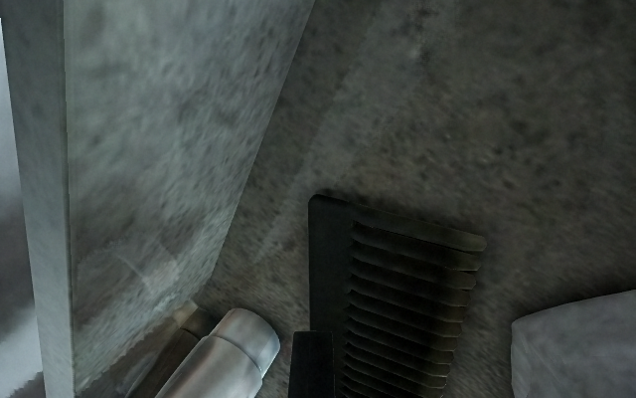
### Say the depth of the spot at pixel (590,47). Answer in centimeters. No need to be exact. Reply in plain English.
Estimated at 9cm.

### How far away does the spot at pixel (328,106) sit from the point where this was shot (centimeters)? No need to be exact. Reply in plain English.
The camera is 12cm from the spot at pixel (328,106).

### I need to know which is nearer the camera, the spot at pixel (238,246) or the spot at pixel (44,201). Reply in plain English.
The spot at pixel (44,201) sits closer.

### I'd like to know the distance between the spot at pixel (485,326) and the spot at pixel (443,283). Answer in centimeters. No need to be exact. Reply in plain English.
The distance is about 3cm.

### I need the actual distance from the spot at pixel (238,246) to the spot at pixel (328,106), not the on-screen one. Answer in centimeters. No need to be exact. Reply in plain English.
Straight line: 9cm.

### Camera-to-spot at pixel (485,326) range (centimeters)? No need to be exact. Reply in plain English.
I'd estimate 14cm.

